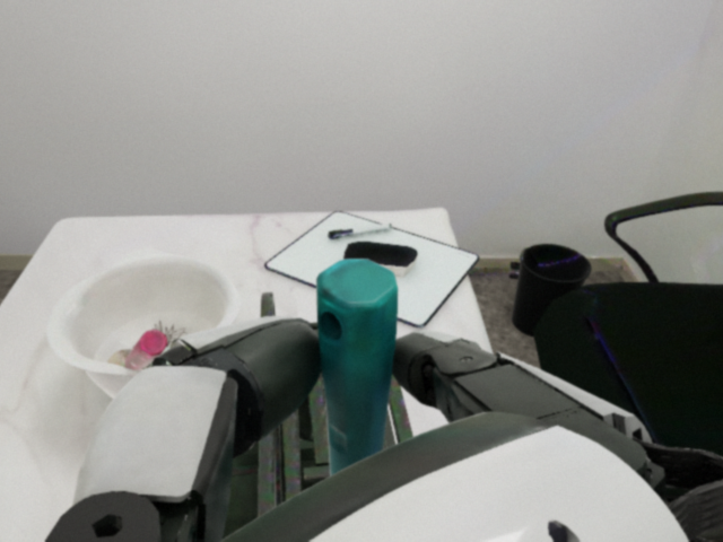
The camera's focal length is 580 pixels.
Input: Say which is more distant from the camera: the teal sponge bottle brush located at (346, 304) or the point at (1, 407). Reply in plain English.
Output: My answer is the point at (1, 407).
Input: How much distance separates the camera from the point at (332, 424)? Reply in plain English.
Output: It's 19.0 cm away.
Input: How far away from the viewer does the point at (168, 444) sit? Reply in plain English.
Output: Depth: 11.2 cm.
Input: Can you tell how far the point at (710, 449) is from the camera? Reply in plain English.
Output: Close to 98.4 cm.
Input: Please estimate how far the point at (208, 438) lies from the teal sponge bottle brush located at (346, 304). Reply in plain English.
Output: About 5.3 cm.
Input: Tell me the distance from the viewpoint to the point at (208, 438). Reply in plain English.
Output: 11.8 cm.
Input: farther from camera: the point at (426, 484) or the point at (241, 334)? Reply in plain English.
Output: That's the point at (241, 334).
